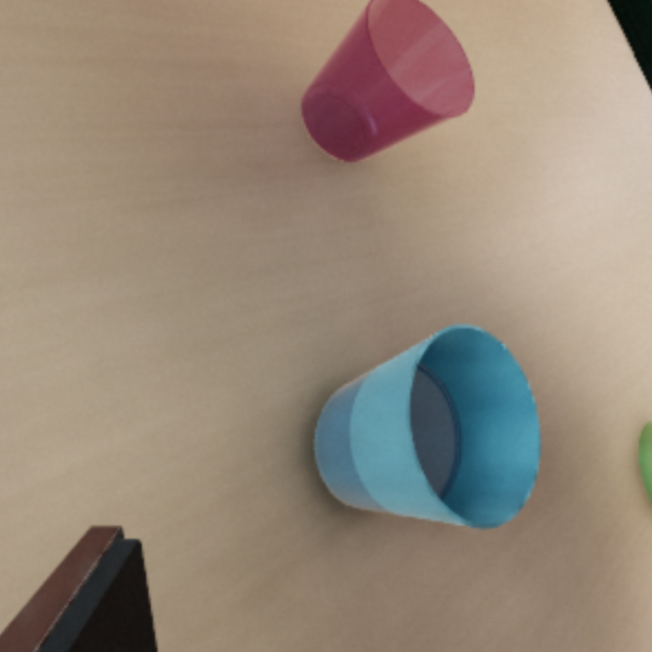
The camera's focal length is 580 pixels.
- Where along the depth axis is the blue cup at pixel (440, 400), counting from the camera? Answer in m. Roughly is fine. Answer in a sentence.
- Measured from the camera, the blue cup at pixel (440, 400) is 0.29 m away.
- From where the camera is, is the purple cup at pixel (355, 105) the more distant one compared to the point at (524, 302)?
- no
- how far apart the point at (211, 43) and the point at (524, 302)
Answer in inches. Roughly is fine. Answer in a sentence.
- The actual distance between the point at (211, 43) and the point at (524, 302) is close to 11 in.
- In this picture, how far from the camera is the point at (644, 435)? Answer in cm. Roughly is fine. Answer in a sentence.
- The distance between the lens and the point at (644, 435) is 44 cm.
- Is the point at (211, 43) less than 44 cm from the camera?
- yes
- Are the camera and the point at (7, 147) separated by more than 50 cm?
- no
